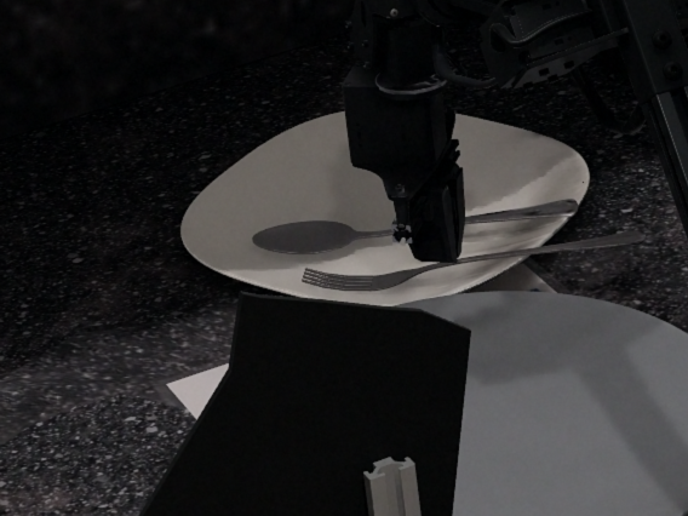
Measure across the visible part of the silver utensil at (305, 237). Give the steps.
True span ≈ 6.7 cm
Opposite edges: (251, 237), (369, 237)
Span in the image = 369 - 251 = 118 px
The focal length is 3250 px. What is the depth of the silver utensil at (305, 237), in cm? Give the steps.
Depth = focal length * true span / span in the image = 3250 * 6.7 / 118 = 184.5 cm
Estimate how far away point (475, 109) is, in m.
1.97
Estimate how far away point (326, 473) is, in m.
1.28
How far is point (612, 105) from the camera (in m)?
1.96
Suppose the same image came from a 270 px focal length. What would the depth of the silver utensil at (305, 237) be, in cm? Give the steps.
Depth = focal length * true span / span in the image = 270 * 6.7 / 118 = 15.3 cm
